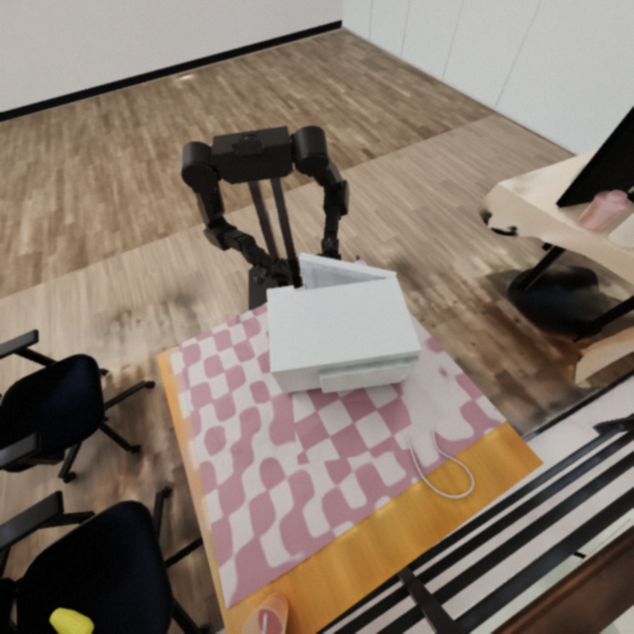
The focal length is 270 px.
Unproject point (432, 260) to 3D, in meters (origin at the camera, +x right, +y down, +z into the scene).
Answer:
(0.946, -0.467, 2.252)

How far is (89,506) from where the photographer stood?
1538 mm

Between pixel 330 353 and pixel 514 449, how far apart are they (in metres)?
0.68

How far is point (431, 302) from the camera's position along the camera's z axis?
2.05 metres

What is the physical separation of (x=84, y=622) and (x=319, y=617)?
804 mm

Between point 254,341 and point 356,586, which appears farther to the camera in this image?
point 254,341

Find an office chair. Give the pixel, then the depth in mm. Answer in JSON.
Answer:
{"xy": [74, 574], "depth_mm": 986}

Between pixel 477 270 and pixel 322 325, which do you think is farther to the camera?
pixel 477 270

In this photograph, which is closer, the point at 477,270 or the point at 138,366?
the point at 138,366

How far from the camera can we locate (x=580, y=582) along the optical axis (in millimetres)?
553

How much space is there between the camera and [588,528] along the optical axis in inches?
29.92

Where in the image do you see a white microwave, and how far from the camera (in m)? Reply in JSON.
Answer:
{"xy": [352, 317], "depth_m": 0.871}

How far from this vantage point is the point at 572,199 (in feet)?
4.35

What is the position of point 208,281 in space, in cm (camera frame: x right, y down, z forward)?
(-90.5, -29.3, 229.1)

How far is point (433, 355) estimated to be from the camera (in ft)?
3.47

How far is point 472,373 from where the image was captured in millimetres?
1768

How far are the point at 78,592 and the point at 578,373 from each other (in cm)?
260.5

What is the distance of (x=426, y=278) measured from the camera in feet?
7.09

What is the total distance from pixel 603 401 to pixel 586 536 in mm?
1239

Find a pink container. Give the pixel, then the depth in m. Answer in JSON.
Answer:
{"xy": [611, 205], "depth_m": 1.184}

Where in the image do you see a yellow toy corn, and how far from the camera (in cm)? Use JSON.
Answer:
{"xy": [60, 619], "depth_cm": 89.1}
